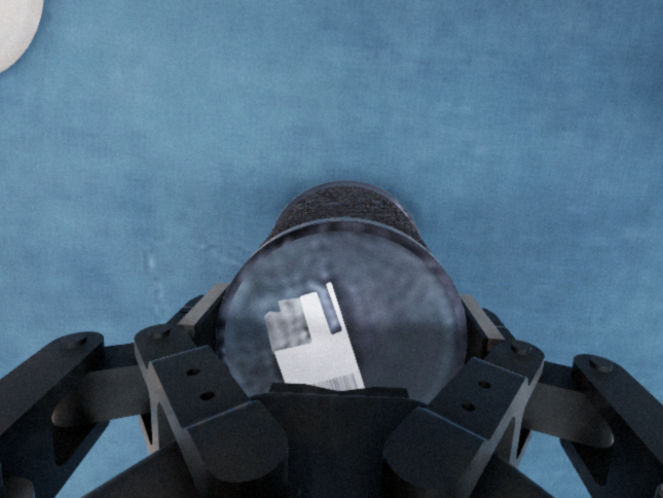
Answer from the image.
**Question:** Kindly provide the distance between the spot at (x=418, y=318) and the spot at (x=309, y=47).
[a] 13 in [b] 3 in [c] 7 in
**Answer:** [c]

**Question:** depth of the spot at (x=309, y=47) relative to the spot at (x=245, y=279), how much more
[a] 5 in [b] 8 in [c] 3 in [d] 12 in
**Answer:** [c]

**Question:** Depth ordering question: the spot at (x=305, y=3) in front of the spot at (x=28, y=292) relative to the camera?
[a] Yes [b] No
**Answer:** [a]

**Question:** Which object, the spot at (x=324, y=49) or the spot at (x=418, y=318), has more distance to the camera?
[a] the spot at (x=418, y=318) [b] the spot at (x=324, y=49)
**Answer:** [b]

